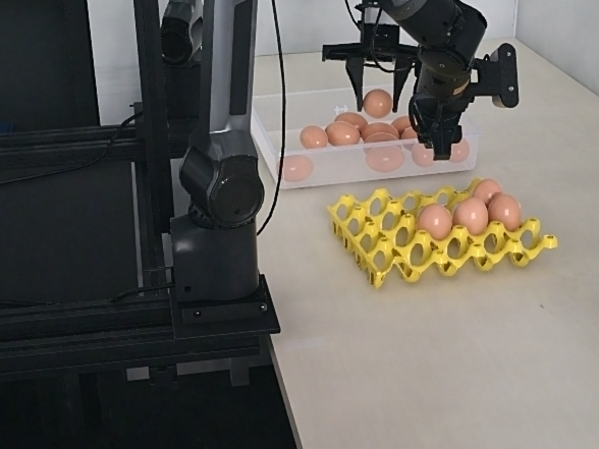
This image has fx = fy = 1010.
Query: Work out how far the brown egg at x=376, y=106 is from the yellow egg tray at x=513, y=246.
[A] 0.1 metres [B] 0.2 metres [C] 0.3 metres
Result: [C]
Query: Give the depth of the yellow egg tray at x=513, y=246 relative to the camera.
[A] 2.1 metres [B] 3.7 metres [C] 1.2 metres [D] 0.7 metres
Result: [C]
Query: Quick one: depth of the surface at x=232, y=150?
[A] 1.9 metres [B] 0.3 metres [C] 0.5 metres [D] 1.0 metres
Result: [D]
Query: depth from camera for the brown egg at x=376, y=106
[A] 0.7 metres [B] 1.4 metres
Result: [B]
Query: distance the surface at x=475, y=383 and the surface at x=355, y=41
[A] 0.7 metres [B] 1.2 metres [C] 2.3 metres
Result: [B]
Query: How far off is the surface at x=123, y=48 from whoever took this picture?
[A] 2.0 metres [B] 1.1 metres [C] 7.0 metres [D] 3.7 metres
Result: [A]
